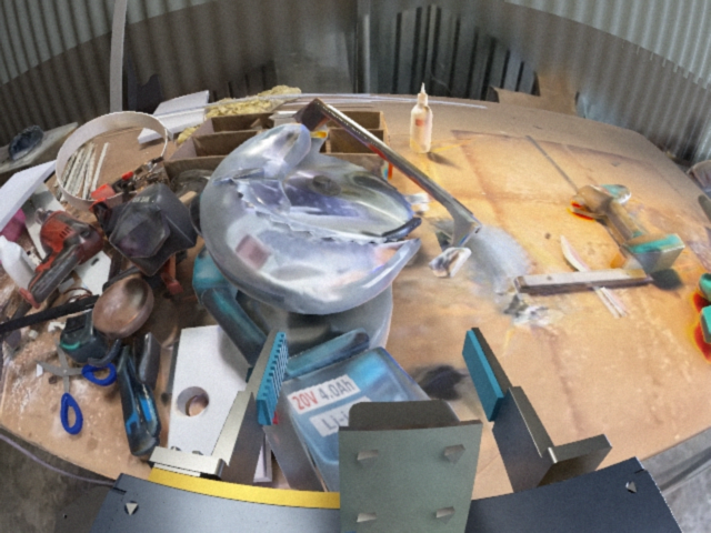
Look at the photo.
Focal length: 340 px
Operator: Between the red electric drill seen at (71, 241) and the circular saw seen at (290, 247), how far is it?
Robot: 42.5 cm
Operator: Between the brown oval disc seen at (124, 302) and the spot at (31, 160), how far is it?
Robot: 143.1 cm
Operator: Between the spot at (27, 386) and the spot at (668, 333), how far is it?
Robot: 89.1 cm
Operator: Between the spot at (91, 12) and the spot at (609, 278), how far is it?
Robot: 206.2 cm
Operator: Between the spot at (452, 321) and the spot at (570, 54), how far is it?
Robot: 154.0 cm
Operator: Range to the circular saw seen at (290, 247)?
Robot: 24.3 cm
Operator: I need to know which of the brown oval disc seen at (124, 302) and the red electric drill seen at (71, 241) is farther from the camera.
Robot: The red electric drill
